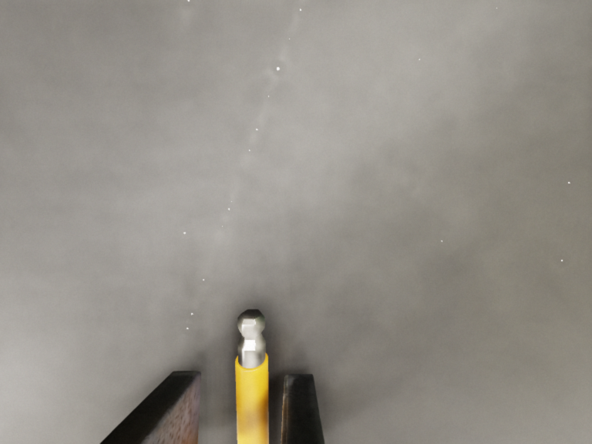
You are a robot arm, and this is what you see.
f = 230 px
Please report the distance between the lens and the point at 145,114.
Close to 5.1 centimeters.
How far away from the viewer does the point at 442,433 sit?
It's about 6.1 centimeters away.
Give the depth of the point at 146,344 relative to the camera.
5.9 centimeters.
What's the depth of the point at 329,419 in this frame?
It's about 6.1 centimeters away.
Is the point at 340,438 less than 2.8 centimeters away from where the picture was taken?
No.
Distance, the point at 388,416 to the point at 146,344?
Looks like 6.6 centimeters.
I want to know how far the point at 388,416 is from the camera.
6.0 centimeters.
